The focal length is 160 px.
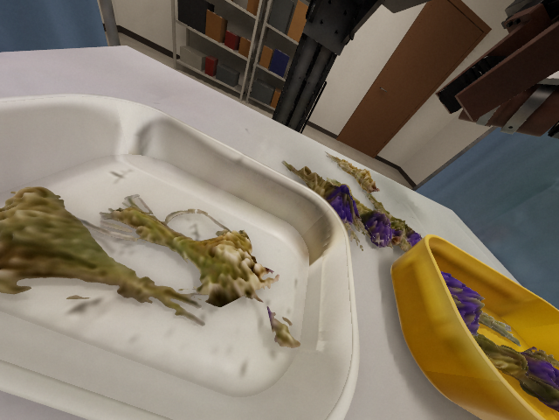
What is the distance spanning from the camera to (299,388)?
8.6cm

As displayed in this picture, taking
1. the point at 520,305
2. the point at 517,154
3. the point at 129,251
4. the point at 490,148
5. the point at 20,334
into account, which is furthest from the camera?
the point at 490,148

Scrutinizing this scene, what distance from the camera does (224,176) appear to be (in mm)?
175

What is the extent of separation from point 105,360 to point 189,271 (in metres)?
0.06

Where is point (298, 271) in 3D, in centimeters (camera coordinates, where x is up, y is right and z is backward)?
(-6.2, 1.9, -16.3)

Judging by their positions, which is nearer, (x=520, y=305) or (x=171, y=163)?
(x=171, y=163)

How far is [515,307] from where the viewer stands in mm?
227

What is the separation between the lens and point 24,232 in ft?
0.26

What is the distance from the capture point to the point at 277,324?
0.11 m

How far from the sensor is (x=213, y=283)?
105mm

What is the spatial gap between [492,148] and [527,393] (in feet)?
2.21

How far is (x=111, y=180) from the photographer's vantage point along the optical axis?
14.7 cm

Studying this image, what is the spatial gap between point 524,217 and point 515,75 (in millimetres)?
526

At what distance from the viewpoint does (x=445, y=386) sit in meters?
0.13

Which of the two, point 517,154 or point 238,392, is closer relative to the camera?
point 238,392

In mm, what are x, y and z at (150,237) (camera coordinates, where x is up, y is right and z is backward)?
(-20, -95, -119)

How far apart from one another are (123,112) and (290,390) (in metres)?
0.24

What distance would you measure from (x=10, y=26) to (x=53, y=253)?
22.24 inches

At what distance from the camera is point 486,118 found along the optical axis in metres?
0.29

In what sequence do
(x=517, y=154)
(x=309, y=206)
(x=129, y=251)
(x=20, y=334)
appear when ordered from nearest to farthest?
1. (x=20, y=334)
2. (x=129, y=251)
3. (x=309, y=206)
4. (x=517, y=154)

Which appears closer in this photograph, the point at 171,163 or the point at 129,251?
the point at 129,251

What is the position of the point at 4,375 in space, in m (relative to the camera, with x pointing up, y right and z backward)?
(-0.044, -0.074, -0.043)

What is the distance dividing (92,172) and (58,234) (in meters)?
0.09
